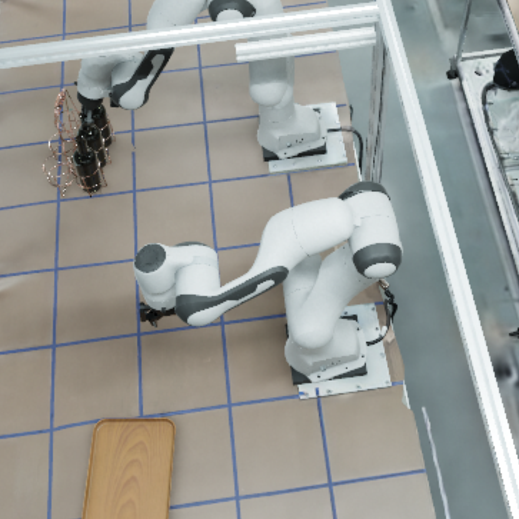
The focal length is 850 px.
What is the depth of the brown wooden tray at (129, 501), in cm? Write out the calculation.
Physical span ≈ 22.0 cm
Edges: (87, 475), (171, 482)
Span in pixels = √((171 − 87)² + (482 − 475)²) = 84 px
Distance from the camera = focal length × physical span / span in pixels = 850 × 22.0 / 84 = 222.6 cm
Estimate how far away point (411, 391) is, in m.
3.147
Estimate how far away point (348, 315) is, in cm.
240.9
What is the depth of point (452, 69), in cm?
386.2
